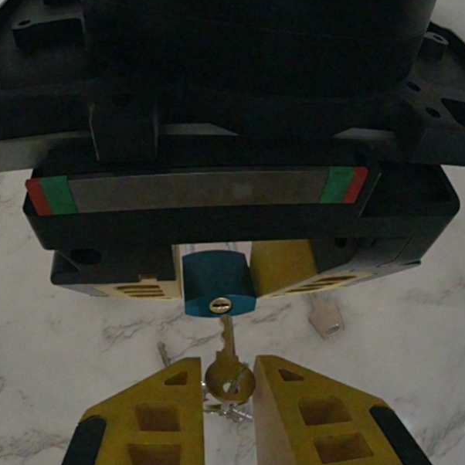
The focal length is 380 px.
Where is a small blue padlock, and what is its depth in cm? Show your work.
Position in the image: (212, 296)
Opposite edges: (183, 282), (251, 278)
Size in the image = √((251 − 183)² + (282 − 278)²) = 68 px
Actual size ≈ 2.4 cm
Distance = focal length × actual size / size in the image = 380 × 2.4 / 68 = 13.4 cm
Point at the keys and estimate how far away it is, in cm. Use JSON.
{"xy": [217, 371], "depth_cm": 9.7}
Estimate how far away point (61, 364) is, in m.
0.231
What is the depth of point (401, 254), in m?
0.061
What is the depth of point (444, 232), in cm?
26.8
